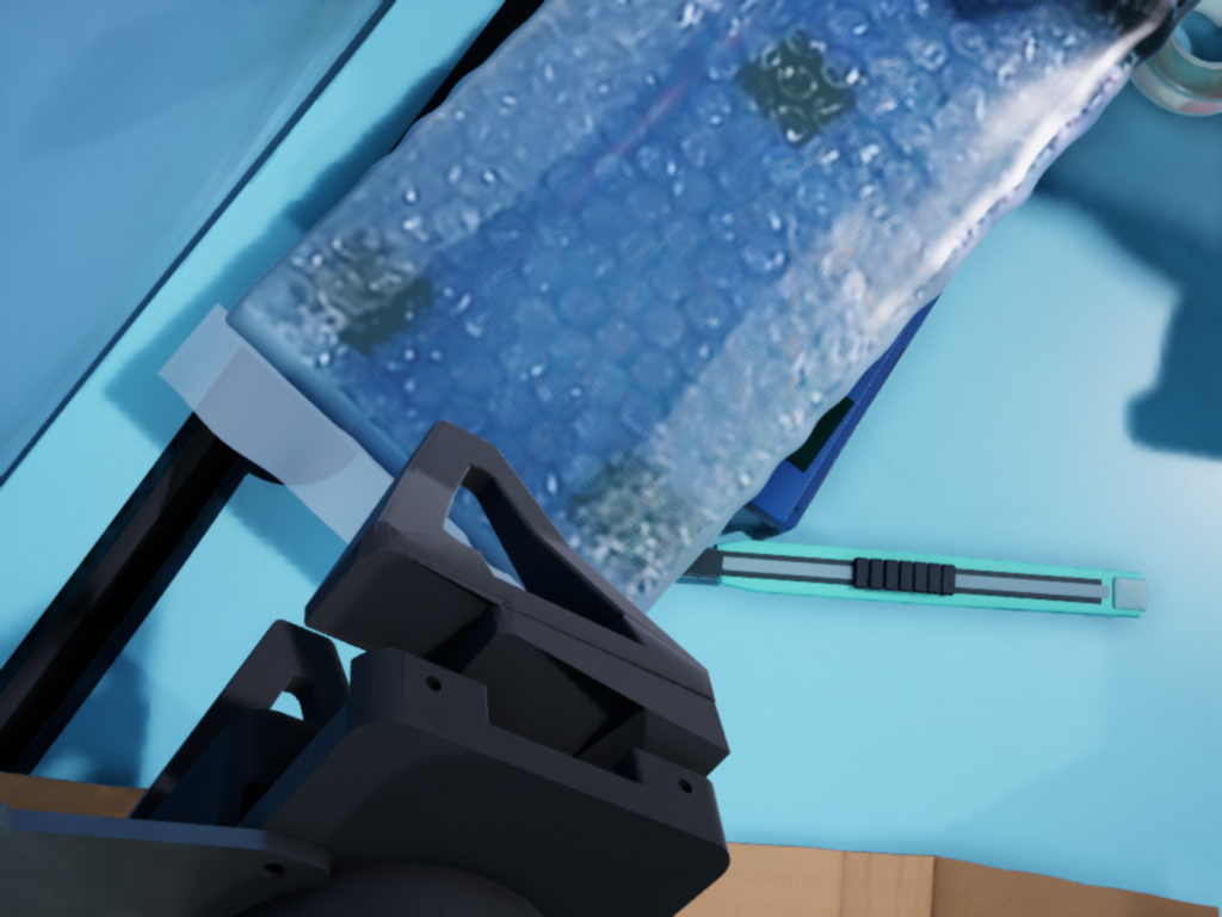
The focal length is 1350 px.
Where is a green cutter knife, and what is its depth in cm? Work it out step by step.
Position in the image: (950, 579)
Edges: (912, 604), (916, 552)
Apparent span = √((916 − 912)² + (604 − 552)²) = 52 px
True span ≈ 1.4 cm
Distance from the camera = focal length × true span / apparent span = 1350 × 1.4 / 52 = 36.3 cm
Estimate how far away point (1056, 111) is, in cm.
35.6
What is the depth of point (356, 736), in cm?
17.5
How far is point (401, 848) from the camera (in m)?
0.190
